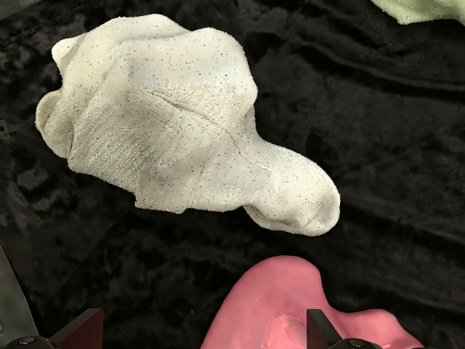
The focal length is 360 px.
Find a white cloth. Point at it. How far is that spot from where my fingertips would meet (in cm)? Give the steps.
Where the fingertips would meet: pixel (206, 321), depth: about 16.6 cm
White cloth: pixel (136, 111), depth: about 22.5 cm
Ahead = object depth - fingertip depth = 22.5 - 16.6 = 5.9 cm
Right of the fingertips: about -4.8 cm
Down from the fingertips: about -10.8 cm
Distance = sqrt(ahead^2 + right^2 + down^2) = sqrt(5.9^2 + (-4.8)^2 + (-10.8)^2) = 13.2 cm
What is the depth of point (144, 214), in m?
0.297
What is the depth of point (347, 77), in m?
0.295
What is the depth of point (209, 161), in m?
0.248
